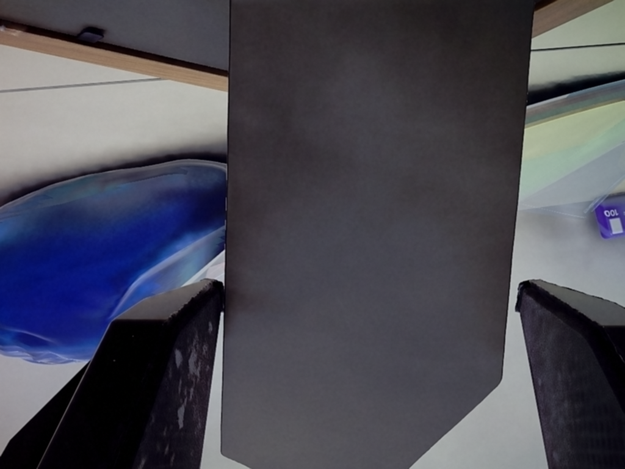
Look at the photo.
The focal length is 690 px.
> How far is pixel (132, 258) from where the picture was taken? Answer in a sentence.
It's about 353 mm away.
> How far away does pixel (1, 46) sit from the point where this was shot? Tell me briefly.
254 mm or so.
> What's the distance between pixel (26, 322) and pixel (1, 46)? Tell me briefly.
Somewhere around 167 mm.
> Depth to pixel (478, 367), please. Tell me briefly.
Somewhere near 107 mm.
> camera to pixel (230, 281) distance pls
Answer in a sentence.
I'd say 100 mm.
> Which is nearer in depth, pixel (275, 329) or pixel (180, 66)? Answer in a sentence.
Pixel (275, 329) is nearer.
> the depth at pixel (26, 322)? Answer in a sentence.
The camera is 369 mm from pixel (26, 322).
